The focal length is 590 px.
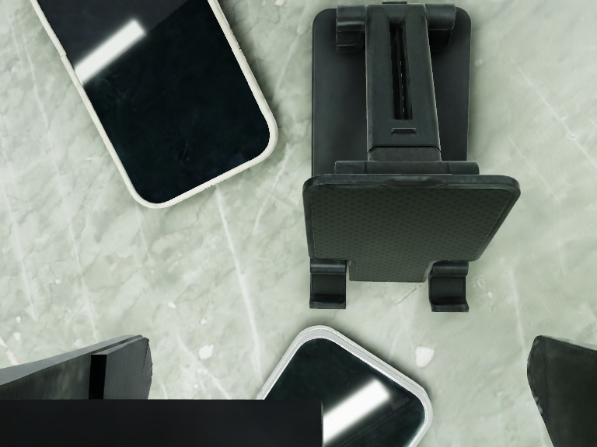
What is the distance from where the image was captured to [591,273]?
28.1 centimetres

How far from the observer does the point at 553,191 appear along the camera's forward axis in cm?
27.8

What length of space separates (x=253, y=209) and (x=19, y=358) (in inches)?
5.63

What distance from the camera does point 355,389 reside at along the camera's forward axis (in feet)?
0.93

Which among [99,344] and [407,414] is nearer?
[99,344]

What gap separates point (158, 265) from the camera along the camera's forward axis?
0.29 metres

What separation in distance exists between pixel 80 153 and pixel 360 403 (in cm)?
18.2

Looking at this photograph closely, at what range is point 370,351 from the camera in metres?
0.29

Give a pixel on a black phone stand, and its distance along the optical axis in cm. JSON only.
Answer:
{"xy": [410, 112], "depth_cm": 22.1}

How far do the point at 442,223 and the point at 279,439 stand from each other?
7.81 inches

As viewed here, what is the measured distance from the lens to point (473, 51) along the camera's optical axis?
27.4 cm

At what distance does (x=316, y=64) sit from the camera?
27.2 cm

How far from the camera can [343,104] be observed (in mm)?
273

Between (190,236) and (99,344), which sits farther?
(190,236)

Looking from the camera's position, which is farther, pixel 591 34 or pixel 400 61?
pixel 591 34

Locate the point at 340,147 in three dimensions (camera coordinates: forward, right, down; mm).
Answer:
(275, 19, -35)

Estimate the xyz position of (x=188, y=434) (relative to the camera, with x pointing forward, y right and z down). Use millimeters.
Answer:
(18, -3, 6)

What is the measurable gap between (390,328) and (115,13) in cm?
19.6
